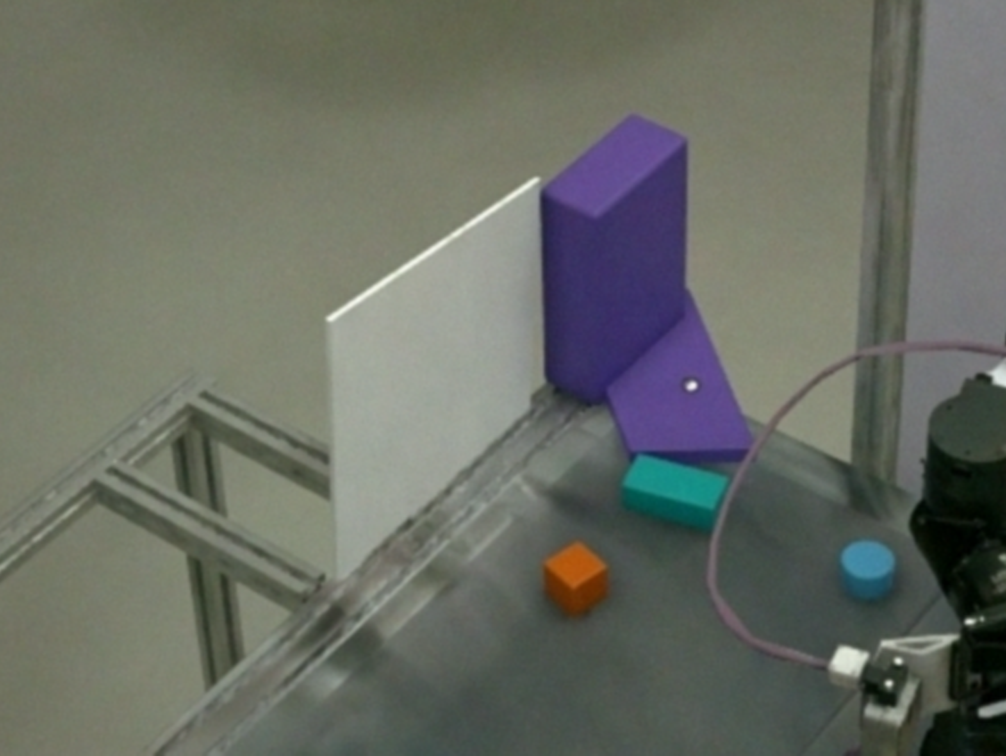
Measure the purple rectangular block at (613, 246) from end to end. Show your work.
True size: about 21.5 cm
Opposite edges: (613, 130), (613, 381)
Size in pixels = 381 - 130 = 251 px
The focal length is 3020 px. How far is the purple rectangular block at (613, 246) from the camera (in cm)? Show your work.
Distance from the camera = focal length * true size / size in pixels = 3020 * 21.5 / 251 = 258.7 cm
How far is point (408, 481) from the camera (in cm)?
241.1
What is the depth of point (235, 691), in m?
2.304
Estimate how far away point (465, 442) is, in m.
2.464
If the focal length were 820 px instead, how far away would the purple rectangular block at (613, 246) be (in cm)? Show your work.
Distance from the camera = focal length * true size / size in pixels = 820 * 21.5 / 251 = 70.2 cm
